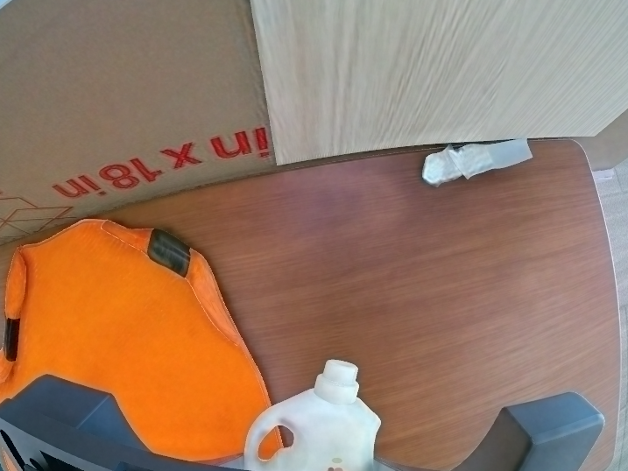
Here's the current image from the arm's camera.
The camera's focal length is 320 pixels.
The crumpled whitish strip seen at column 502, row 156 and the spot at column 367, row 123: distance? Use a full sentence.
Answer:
The distance separating the crumpled whitish strip seen at column 502, row 156 and the spot at column 367, row 123 is roughly 11.4 centimeters.
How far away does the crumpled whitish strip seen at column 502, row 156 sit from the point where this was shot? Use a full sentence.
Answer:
The camera depth at the crumpled whitish strip seen at column 502, row 156 is 20.6 centimeters.
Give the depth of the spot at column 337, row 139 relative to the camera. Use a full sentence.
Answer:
The camera sees the spot at column 337, row 139 at a depth of 18.7 centimeters.
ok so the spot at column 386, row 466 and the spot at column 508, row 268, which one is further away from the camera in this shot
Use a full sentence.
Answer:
Of the spot at column 386, row 466 and the spot at column 508, row 268, the camera is farther from the spot at column 508, row 268.
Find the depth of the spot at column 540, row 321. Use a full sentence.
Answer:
The spot at column 540, row 321 appears at a camera distance of 18.8 centimeters.
